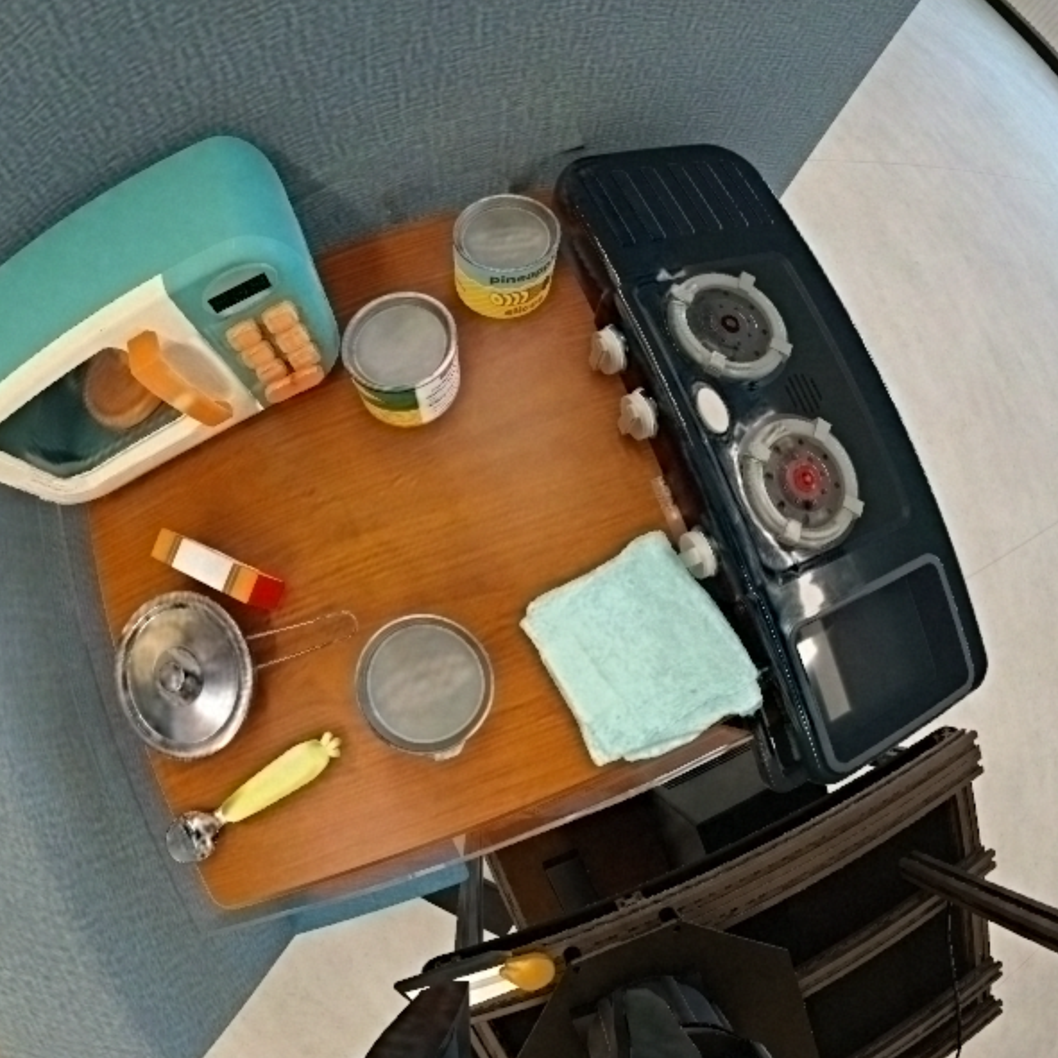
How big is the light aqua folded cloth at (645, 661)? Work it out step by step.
Actual size ≈ 12.2 cm
Edge pixels: (596, 568), (689, 742)
Apparent size = sqrt((689 - 596)^2 + (742 - 568)^2) = 197 px
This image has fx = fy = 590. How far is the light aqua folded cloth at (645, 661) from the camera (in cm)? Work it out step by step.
Distance = focal length * actual size / apparent size = 590 * 12.2 / 197 = 36.5 cm
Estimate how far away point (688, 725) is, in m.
0.36
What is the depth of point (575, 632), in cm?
35.1
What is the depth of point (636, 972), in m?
0.33
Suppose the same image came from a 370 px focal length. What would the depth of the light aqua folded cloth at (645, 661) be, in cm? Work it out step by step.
Distance = focal length * actual size / apparent size = 370 * 12.2 / 197 = 22.9 cm
